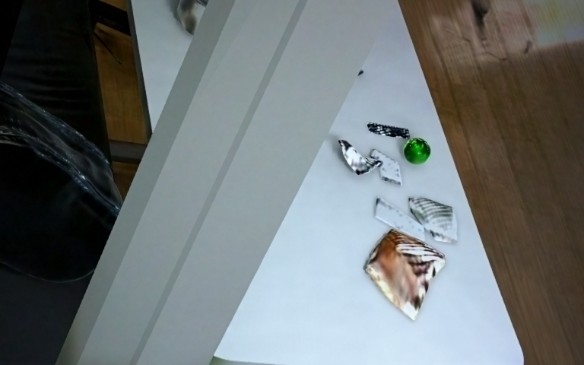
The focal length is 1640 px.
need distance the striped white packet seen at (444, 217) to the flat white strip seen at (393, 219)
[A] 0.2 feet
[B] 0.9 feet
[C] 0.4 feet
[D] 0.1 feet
C
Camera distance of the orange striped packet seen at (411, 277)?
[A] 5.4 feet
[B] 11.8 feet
B
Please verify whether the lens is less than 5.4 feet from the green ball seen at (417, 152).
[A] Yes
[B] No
B
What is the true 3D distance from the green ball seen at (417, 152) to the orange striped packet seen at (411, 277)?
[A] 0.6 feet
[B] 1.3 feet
B
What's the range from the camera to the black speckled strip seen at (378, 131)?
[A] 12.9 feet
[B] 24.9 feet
A
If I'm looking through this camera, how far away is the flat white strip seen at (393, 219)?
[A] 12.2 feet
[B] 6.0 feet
A
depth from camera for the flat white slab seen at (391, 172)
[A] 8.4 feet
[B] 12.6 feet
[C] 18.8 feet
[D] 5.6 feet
B
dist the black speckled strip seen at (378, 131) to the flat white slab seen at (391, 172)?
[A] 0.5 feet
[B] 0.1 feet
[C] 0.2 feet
A
